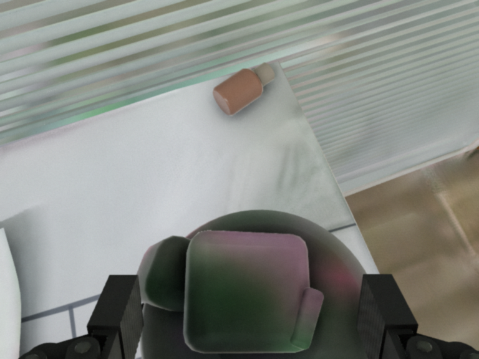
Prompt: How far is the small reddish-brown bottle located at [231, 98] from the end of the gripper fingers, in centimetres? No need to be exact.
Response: 27 cm

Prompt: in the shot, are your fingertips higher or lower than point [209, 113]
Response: lower

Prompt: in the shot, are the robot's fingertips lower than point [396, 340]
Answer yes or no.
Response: no

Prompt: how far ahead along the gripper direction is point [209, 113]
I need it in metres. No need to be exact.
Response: 0.29 m

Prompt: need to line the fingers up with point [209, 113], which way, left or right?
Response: left

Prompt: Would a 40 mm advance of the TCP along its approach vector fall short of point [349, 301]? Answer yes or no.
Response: no

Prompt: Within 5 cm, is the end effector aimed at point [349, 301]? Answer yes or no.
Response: yes

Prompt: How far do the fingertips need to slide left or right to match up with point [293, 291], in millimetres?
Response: right: 13 mm

